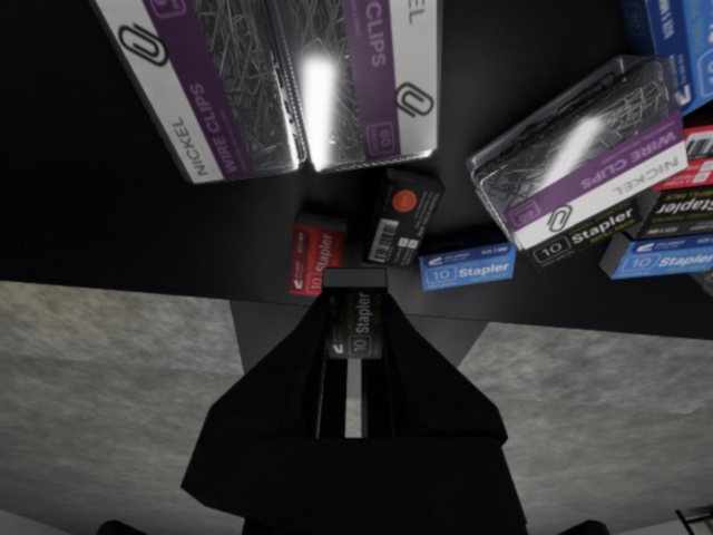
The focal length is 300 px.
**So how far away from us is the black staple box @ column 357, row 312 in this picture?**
Approximately 13.2 cm

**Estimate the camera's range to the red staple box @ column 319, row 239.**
Approximately 15.6 cm

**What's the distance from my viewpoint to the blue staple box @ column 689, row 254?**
Approximately 16.0 cm

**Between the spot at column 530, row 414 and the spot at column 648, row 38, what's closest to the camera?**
The spot at column 648, row 38

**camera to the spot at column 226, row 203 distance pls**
Approximately 15.8 cm

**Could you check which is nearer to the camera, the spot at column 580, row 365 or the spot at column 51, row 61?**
The spot at column 51, row 61

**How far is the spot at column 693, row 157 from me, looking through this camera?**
Approximately 12.6 cm

